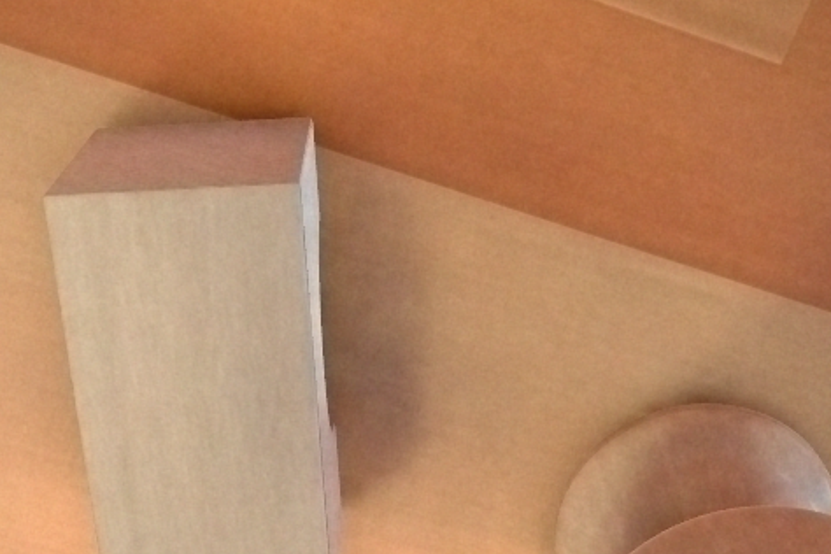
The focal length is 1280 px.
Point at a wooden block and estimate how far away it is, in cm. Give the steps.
Position in the image: (195, 286)
Opposite edges: (73, 392), (324, 374)
Apparent size = sqrt((324 - 73)^2 + (392 - 374)^2) = 252 px
Actual size ≈ 2.9 cm
Depth = focal length * actual size / apparent size = 1280 * 2.9 / 252 = 14.7 cm
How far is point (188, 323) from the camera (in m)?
0.147
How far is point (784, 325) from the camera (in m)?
0.180
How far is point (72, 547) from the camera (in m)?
0.194
